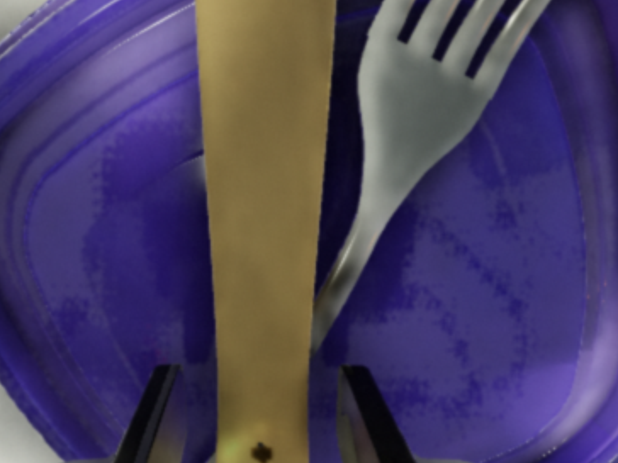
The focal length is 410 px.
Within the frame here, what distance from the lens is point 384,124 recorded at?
83 mm

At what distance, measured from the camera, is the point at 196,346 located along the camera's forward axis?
3.99 inches

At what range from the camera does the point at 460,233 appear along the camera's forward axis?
0.322 feet

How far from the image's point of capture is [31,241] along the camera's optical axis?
0.297 feet

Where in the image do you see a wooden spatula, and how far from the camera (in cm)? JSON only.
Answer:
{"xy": [252, 68], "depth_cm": 7.2}

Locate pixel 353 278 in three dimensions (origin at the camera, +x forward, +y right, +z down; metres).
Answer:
(0.085, 0.009, 0.011)

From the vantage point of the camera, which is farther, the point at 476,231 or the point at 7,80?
the point at 476,231

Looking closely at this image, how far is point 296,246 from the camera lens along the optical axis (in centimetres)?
7.9

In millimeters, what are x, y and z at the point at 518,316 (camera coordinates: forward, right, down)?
(106, 52, 23)

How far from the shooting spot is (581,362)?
0.372ft

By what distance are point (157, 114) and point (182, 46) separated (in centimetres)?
1.4

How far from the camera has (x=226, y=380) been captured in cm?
8.4

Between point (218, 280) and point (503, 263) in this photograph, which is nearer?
point (218, 280)

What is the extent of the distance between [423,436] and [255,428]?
56 millimetres

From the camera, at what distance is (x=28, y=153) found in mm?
88

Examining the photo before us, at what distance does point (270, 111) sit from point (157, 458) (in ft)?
0.21

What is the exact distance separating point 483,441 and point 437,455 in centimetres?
1.4

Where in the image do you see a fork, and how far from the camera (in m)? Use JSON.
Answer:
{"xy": [410, 109], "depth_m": 0.084}
